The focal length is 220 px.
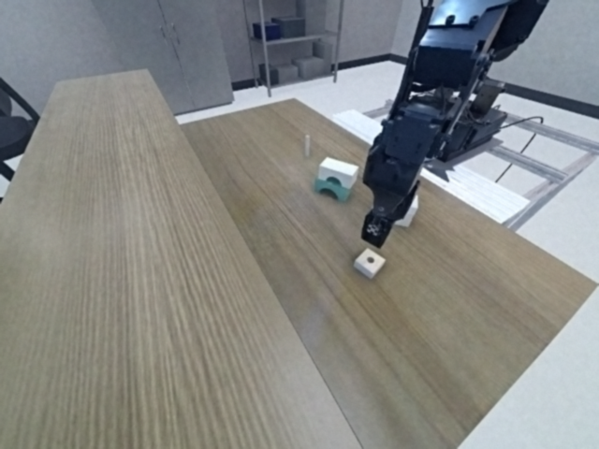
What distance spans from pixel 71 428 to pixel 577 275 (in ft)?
1.706

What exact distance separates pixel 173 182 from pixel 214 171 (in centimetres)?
26.0

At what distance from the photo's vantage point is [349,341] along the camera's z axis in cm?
24.9

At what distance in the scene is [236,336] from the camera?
12.9 cm

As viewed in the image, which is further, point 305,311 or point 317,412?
point 305,311

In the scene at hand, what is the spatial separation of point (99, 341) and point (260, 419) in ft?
0.338

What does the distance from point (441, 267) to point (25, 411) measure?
1.281 feet

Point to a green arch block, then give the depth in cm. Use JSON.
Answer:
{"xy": [329, 182], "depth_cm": 39.3}

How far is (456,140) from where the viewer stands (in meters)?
0.455

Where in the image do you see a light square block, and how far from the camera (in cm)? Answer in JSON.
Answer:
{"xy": [362, 264], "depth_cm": 29.8}

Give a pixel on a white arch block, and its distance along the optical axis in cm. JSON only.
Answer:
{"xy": [339, 166], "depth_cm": 37.5}

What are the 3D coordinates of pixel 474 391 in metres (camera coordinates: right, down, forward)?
(0.173, 0.164, 0.218)

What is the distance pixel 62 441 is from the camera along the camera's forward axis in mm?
101

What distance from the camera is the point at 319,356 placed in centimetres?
24.0

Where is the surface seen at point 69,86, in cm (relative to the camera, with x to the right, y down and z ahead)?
(-45.7, -27.4, 44.1)

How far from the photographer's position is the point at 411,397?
21.6cm

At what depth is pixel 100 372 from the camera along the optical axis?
0.118 meters

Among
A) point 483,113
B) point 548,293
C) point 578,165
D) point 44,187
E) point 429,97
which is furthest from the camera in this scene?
point 578,165

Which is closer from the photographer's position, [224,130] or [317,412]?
[317,412]

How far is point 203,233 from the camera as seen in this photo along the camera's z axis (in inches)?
7.16
